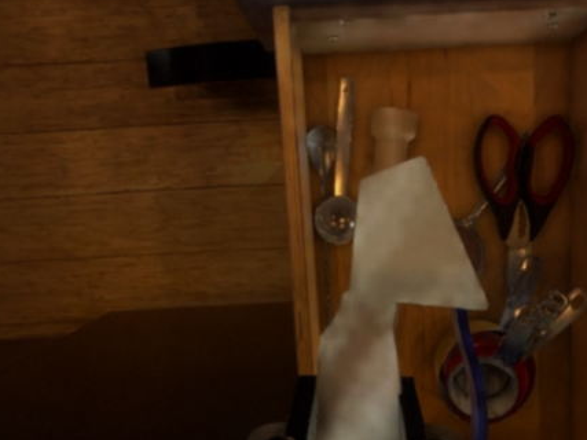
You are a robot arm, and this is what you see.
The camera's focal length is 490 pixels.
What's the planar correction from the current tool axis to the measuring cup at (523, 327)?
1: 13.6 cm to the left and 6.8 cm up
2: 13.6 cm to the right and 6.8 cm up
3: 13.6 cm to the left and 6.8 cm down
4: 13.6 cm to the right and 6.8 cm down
4
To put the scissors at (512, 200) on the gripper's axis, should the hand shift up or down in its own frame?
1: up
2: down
1
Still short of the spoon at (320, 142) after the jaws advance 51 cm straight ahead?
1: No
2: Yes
1
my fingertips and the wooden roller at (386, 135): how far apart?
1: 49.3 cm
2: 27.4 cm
2
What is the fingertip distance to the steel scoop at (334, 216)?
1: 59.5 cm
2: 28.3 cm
2
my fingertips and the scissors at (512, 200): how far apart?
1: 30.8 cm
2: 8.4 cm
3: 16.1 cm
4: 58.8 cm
1
